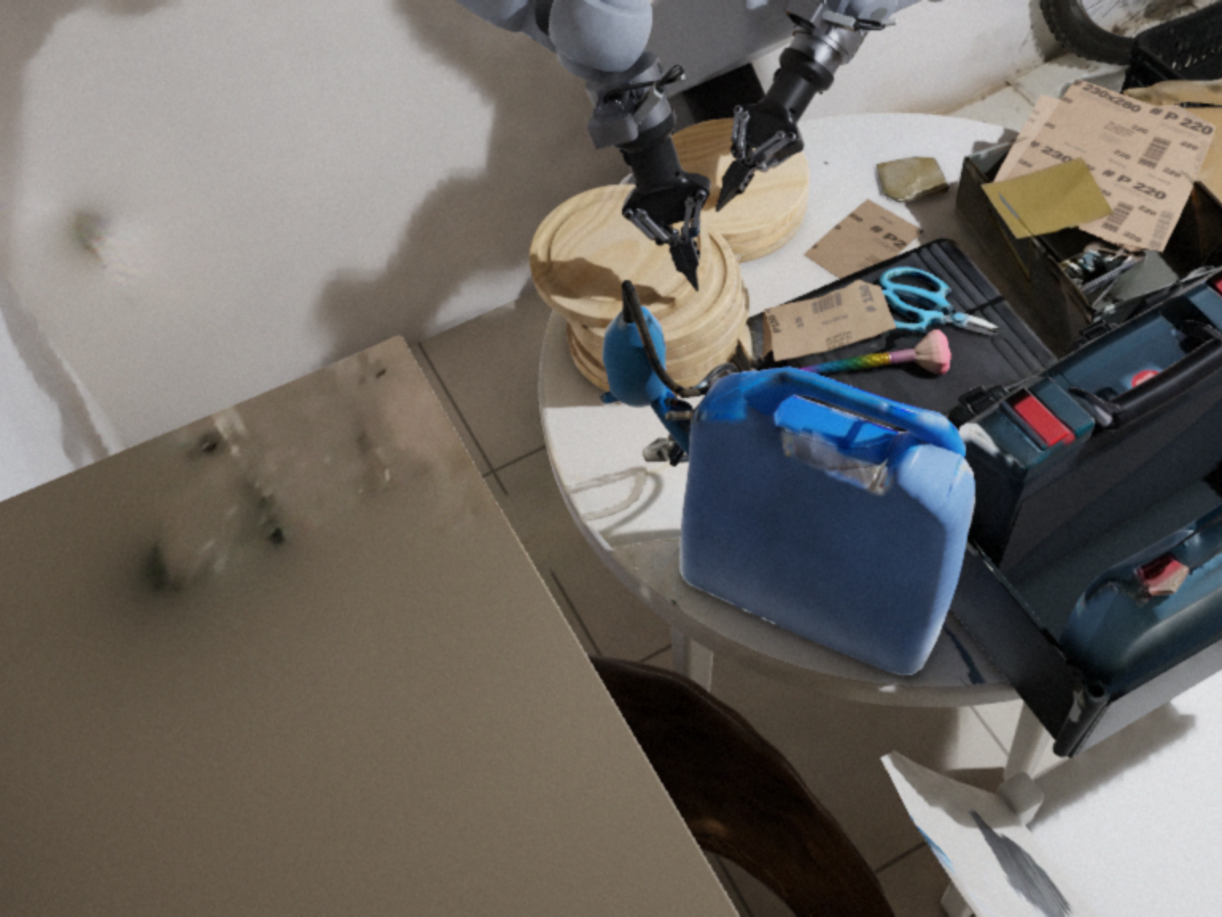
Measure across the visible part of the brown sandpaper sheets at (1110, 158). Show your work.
Physical size ≈ 18.9 cm
Edges: (1042, 126), (1188, 196)
Size in pixels = √((1188 - 1042)² + (196 - 126)²) = 162 px
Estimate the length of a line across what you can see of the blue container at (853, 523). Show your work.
Physical size ≈ 25.1 cm
Edges: (687, 470), (962, 558)
Size in pixels = √((962 - 687)² + (558 - 470)²) = 289 px
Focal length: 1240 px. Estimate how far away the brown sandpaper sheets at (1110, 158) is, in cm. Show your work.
Depth = focal length · physical size / size in pixels = 1240 · 18.9 / 162 = 144.7 cm
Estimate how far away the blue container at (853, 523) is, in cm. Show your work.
Depth = focal length · physical size / size in pixels = 1240 · 25.1 / 289 = 107.7 cm
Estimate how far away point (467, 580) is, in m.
0.787
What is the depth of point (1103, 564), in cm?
126.8
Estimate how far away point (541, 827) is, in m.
0.696
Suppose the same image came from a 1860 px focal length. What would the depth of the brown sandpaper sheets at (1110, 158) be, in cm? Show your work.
Depth = focal length · physical size / size in pixels = 1860 · 18.9 / 162 = 217.0 cm
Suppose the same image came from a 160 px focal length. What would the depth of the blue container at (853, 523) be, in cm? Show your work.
Depth = focal length · physical size / size in pixels = 160 · 25.1 / 289 = 13.9 cm
